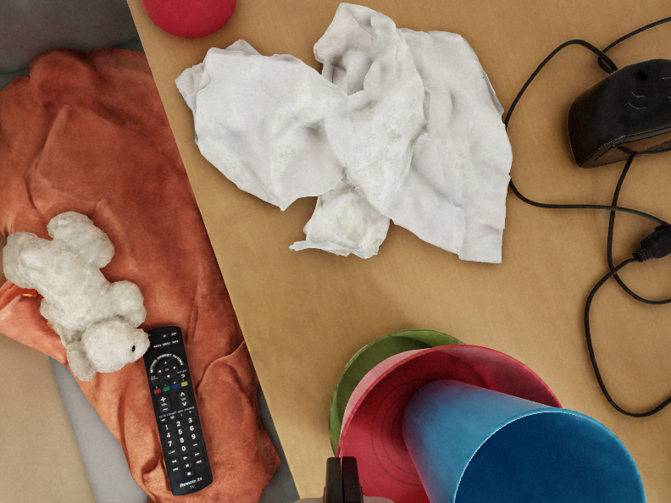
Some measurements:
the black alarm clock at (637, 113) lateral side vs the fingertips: Right
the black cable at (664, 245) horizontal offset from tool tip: Right by 273 mm
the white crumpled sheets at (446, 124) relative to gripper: Right by 90 mm, then up by 222 mm, then forward by 120 mm
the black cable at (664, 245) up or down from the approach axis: Up
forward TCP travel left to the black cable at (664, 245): 129 mm
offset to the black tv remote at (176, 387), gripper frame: Left by 204 mm, then down by 38 mm, then forward by 288 mm
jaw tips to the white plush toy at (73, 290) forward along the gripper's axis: 209 mm
